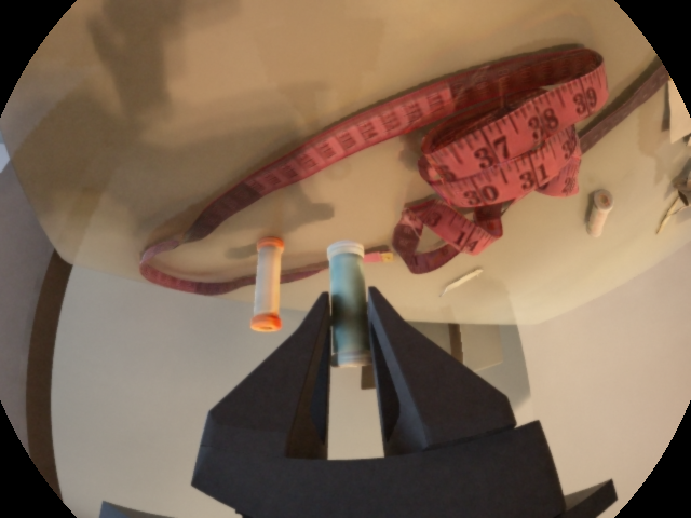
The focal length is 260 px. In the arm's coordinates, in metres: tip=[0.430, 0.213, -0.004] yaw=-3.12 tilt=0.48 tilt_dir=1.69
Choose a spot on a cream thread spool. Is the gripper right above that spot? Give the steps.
Cream thread spool: pixel (272, 245)
Where the gripper would land: (339, 203)
Error right in the picture ≈ -0.044 m
Error up in the picture ≈ -0.026 m
Picture right, in the arm's axes = (cos(yaw), sin(yaw)) = (cos(-3.12), sin(-3.12)) = (-1.000, -0.022)
Picture up, in the arm's axes = (-sin(yaw), cos(yaw)) = (0.022, -1.000)
Move = error right × picture right + error up × picture up = -0.044 × (-1.000, -0.022) + (-0.026) × (0.022, -1.000) = (0.043, 0.027) m
New position = tip + move = (0.430, 0.213) + (0.043, 0.027) = (0.473, 0.240) m
Length of the move = √(0.043² + 0.027²) = 0.051 m
Lined up (within 0.02 m)? 0.051 ≥ 0.02, so no
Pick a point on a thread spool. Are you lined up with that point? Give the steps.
Thread spool: pixel (600, 199)
Where the gripper would land: (339, 203)
Error right in the picture ≈ 0.211 m
Error up in the picture ≈ 0.011 m
Picture right, in the arm's axes = (cos(yaw), sin(yaw)) = (cos(-3.12), sin(-3.12)) = (-1.000, -0.022)
Picture up, in the arm's axes = (-sin(yaw), cos(yaw)) = (0.022, -1.000)
Move = error right × picture right + error up × picture up = 0.211 × (-1.000, -0.022) + 0.011 × (0.022, -1.000) = (-0.211, -0.016) m
New position = tip + move = (0.430, 0.213) + (-0.211, -0.016) = (0.219, 0.197) m
Length of the move = √((-0.211)² + (-0.016)²) = 0.212 m
Lined up (within 0.02 m)? 0.212 ≥ 0.02, so no
